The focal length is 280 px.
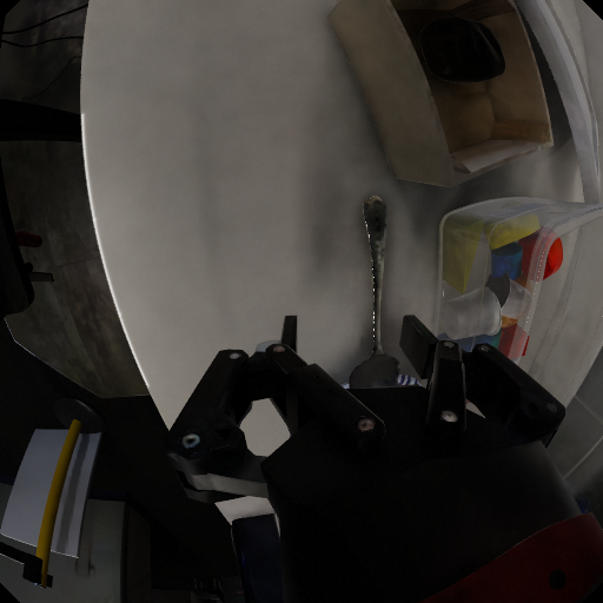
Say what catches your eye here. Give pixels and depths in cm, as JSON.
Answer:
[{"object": "plastic lid", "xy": [591, 187], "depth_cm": 15.4}]

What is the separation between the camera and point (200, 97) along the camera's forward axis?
0.13m

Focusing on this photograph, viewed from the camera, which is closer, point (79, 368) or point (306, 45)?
point (306, 45)

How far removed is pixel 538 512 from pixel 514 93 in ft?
0.88

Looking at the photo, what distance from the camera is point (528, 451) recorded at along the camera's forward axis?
40 mm

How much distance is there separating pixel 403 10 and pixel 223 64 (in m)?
0.14

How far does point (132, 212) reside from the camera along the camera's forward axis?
156 mm

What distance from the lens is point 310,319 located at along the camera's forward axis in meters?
0.23

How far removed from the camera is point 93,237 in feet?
2.84

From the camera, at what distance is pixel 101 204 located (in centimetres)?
14.7

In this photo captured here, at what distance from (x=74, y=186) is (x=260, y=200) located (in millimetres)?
1066

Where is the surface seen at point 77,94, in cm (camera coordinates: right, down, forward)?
(-81.1, -74.7, 59.8)

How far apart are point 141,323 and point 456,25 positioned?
1.013 ft

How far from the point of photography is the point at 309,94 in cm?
14.9

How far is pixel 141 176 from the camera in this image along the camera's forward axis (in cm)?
14.7

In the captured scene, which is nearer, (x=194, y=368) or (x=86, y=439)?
(x=194, y=368)

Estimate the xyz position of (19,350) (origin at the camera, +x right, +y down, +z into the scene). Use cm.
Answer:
(-147.1, 25.5, 94.2)
